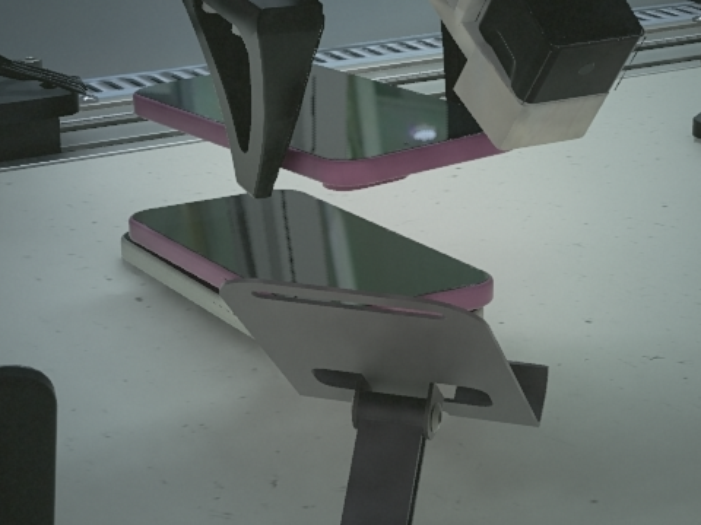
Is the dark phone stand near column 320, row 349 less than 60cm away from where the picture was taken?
yep
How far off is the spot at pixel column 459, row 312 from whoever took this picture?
43.4cm
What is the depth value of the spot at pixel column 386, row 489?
48.4cm
